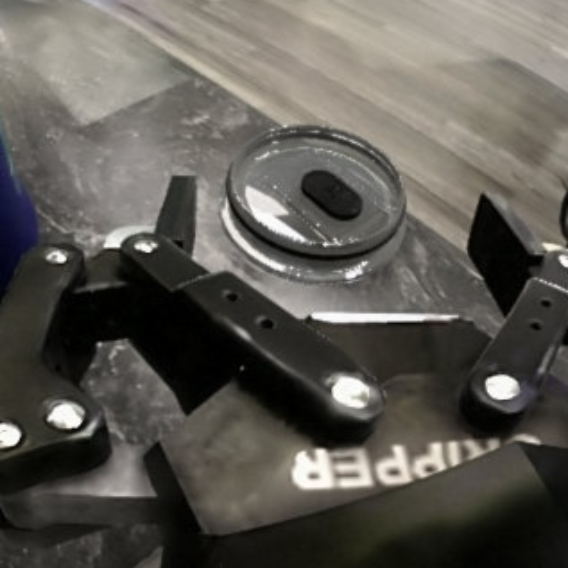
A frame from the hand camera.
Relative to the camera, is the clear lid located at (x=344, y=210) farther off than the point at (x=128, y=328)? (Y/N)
Y
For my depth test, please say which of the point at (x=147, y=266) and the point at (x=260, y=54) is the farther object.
the point at (x=260, y=54)
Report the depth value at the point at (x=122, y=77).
307 mm
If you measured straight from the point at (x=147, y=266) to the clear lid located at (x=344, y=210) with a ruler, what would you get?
136 mm
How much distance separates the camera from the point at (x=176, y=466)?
72 mm
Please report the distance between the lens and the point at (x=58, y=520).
76 mm
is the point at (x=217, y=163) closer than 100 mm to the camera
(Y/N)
N
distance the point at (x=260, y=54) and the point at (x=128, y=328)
2048 mm
